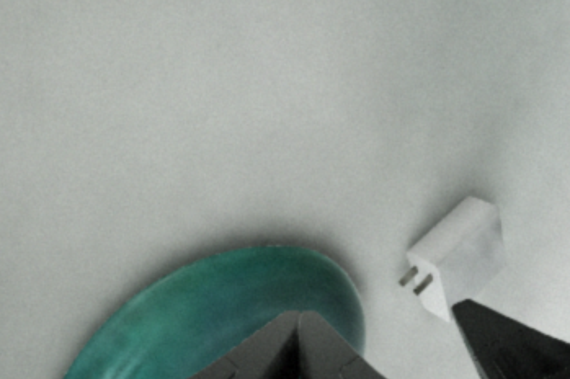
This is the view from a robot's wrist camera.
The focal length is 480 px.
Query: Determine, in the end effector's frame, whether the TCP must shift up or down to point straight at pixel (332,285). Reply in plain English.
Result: Go down.
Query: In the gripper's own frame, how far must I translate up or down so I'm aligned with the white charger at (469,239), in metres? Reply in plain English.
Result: Shift 0.058 m down.
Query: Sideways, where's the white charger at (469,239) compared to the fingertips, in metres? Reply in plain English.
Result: Approximately 0.096 m right.
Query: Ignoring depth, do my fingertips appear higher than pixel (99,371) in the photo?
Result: Yes.
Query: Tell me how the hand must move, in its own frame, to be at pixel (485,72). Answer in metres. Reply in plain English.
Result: It's 0.102 m right, 0.035 m up and 0.204 m forward.
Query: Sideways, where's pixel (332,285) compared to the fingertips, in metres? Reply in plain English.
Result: Approximately 0.009 m right.
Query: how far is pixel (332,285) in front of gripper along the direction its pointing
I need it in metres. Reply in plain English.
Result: 0.111 m or so.
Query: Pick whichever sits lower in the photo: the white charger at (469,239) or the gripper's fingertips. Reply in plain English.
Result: In the photo, the gripper's fingertips appear lower than the white charger at (469,239).
